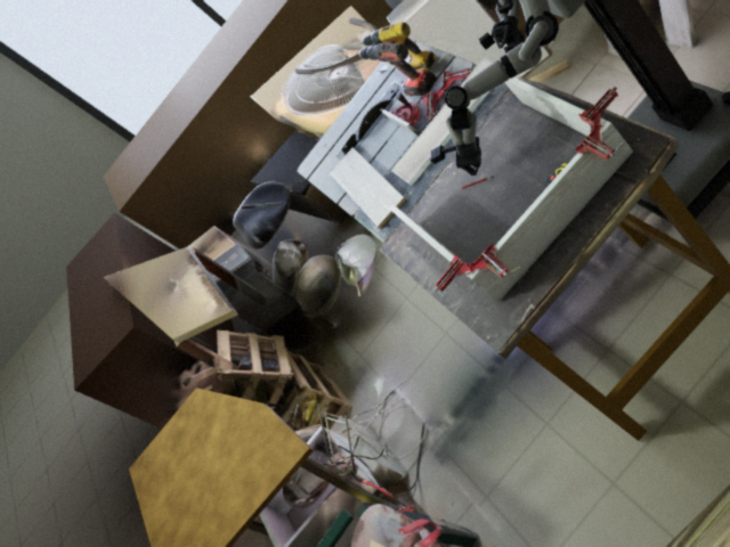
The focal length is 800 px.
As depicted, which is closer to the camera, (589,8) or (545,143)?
(545,143)

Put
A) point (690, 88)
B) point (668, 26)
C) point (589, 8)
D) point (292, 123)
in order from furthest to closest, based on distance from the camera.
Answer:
1. point (292, 123)
2. point (668, 26)
3. point (690, 88)
4. point (589, 8)

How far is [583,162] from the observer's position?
202.9 cm

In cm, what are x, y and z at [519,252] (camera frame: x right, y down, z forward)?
(40.5, -5.5, 208.7)

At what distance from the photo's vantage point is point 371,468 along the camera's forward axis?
3.149m

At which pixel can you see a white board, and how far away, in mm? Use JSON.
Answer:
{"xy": [378, 196], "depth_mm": 2702}

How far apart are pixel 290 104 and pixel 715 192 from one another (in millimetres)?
2118

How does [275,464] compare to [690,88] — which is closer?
[275,464]

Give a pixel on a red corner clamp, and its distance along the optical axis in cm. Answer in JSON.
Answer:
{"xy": [485, 262], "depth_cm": 205.6}

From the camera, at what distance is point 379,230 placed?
264.5 cm

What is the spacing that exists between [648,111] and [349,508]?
1907 mm

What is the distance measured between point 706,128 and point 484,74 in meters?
1.109

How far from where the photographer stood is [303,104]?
154.58 inches

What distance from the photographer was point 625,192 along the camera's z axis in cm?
203.7

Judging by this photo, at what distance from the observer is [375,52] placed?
2770 mm

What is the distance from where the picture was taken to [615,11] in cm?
251.2

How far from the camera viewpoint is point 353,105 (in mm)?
3143

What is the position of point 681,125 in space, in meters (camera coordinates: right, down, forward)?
(1.139, -0.531, 2.867)

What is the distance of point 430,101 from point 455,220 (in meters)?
0.561
